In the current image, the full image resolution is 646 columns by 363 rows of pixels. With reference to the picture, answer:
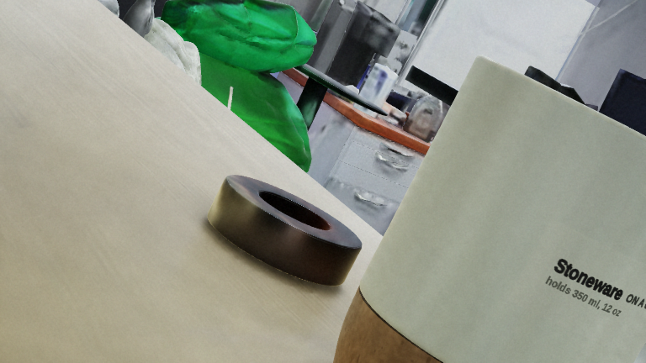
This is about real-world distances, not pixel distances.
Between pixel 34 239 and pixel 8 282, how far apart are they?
0.045m

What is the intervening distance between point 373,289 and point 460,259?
3.5cm

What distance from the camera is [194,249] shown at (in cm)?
43.5

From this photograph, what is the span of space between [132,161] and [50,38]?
9.66 inches

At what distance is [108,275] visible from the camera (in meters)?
0.359

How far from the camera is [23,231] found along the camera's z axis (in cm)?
36.0

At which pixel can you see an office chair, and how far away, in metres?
(336, 89), 2.382 metres

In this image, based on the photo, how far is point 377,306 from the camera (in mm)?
343

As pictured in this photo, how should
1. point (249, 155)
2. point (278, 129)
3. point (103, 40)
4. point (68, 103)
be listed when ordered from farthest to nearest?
point (278, 129), point (103, 40), point (249, 155), point (68, 103)

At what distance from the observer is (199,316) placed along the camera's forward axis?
14.36 inches

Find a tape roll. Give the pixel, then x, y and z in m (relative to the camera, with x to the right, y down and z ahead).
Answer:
(244, 222), at (-0.032, 0.017, 0.464)

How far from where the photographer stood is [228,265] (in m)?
0.437

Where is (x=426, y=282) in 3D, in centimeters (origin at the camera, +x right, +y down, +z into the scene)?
(3.0, 2.9, 33.1)

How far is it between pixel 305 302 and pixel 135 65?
1.325 feet

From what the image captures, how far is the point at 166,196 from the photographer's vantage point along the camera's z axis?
19.35 inches

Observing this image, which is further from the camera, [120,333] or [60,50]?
[60,50]

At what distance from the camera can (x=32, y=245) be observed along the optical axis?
1.153ft

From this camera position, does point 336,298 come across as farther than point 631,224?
Yes

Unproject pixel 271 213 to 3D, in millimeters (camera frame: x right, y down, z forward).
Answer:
(-21, 13, 461)
